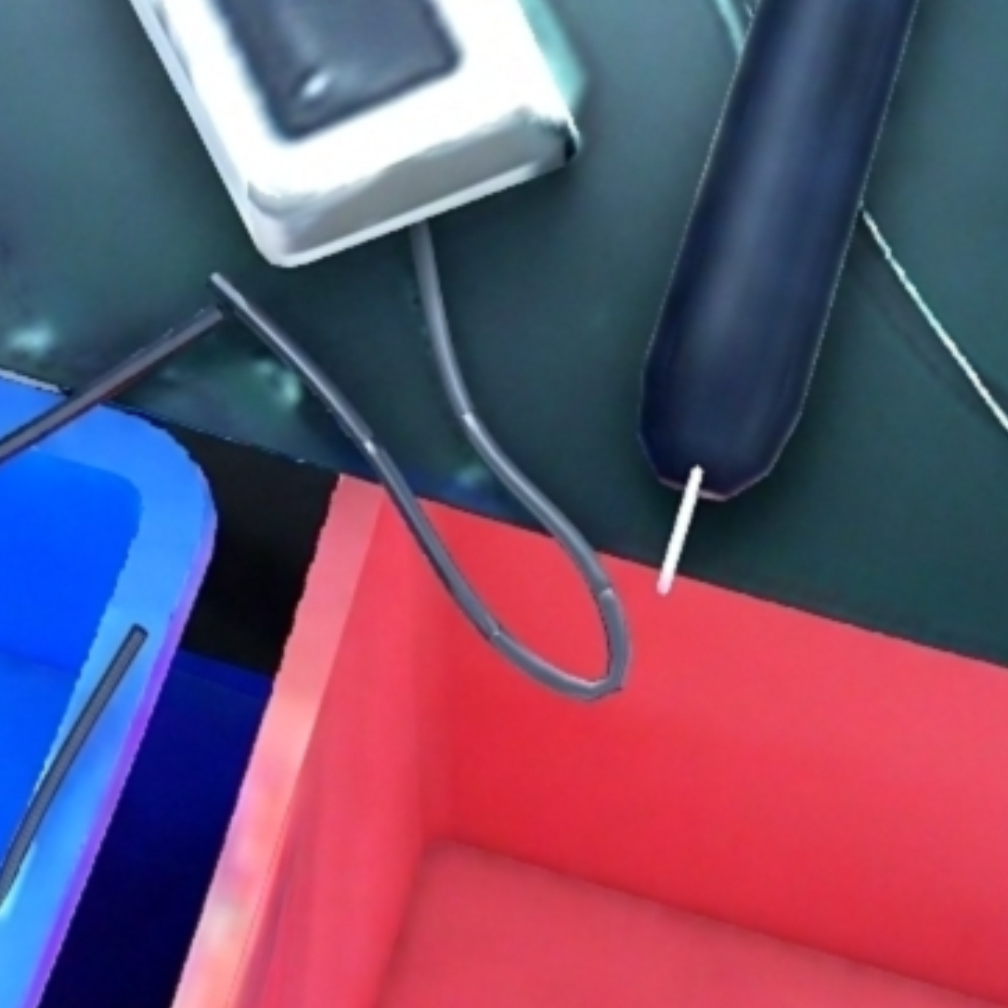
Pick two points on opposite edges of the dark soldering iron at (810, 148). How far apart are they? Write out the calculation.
Actual size: about 3.5 cm
Edge pixels: (719, 122), (870, 165)
Size in the image = sqrt((870 - 719)^2 + (165 - 122)^2) = 157 px
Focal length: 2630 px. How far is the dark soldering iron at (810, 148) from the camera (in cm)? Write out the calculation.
Depth = focal length * actual size / size in the image = 2630 * 3.5 / 157 = 58.6 cm
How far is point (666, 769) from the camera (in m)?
0.842
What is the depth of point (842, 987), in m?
0.965
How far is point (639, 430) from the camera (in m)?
0.570
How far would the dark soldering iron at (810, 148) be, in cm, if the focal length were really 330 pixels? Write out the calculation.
Depth = focal length * actual size / size in the image = 330 * 3.5 / 157 = 7.4 cm
